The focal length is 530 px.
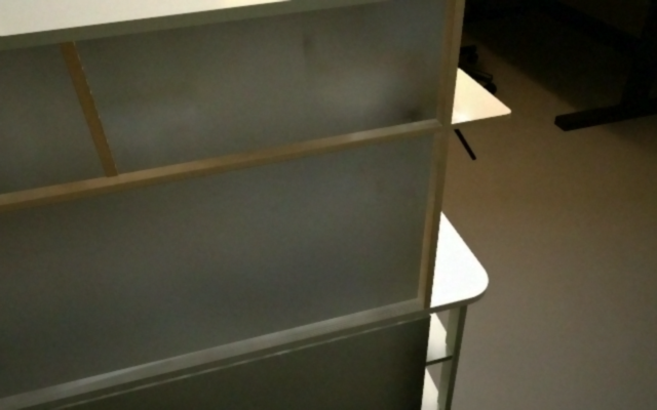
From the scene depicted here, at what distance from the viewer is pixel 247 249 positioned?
1.874ft

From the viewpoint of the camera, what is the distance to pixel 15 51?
0.397m

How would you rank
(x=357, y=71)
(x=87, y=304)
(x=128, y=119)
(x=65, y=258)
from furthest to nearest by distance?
(x=87, y=304), (x=65, y=258), (x=357, y=71), (x=128, y=119)

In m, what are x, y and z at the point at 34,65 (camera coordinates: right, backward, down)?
(-0.224, -0.406, -0.106)

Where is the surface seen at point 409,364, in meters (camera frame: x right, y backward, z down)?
(0.111, -0.733, 0.219)

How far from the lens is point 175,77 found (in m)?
0.439

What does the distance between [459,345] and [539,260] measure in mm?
807

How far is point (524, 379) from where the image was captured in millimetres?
1222

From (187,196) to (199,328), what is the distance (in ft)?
0.614

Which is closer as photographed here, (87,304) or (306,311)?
(87,304)

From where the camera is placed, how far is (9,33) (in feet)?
1.243

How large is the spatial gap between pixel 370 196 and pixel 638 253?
50.81 inches

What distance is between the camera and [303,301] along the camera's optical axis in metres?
0.641

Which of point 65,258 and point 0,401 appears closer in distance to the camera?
point 65,258

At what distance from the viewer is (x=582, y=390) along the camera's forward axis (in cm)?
119.4

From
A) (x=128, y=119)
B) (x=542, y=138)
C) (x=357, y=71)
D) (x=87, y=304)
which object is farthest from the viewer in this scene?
(x=542, y=138)

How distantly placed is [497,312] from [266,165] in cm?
105.1

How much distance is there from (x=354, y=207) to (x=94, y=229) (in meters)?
0.260

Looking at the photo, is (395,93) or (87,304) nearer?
(395,93)

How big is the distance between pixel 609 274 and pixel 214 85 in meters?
1.376

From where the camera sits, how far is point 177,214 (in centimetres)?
52.2

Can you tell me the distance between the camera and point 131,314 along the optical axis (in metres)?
0.581

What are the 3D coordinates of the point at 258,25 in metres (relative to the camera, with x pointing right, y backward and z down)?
(-0.057, -0.433, -0.146)
